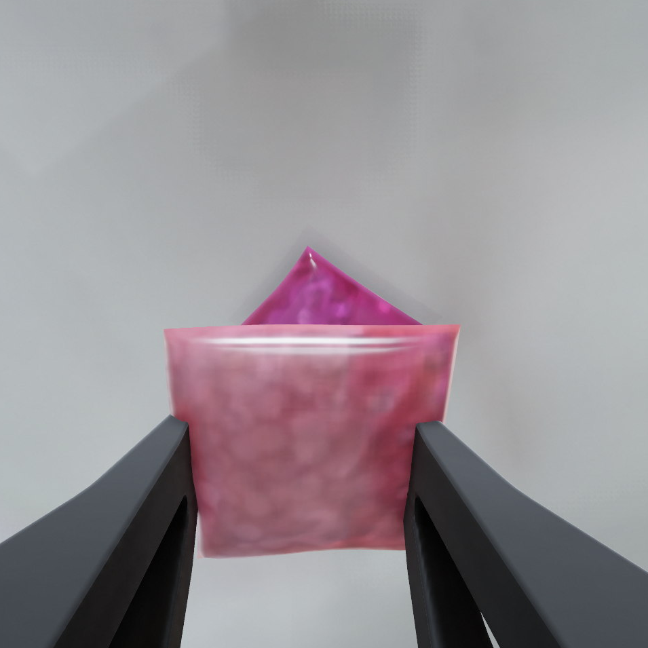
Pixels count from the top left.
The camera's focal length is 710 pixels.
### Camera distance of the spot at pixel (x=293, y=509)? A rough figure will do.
It's 4 inches away.

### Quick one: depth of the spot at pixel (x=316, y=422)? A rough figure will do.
I'd say 4 inches.

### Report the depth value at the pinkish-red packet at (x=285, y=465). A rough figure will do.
Maybe 4 inches.

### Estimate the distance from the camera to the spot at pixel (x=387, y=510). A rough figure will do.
Estimated at 4 inches.

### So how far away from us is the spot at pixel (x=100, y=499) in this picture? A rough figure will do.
Around 3 inches.

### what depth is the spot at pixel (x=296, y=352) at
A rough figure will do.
I'd say 4 inches.

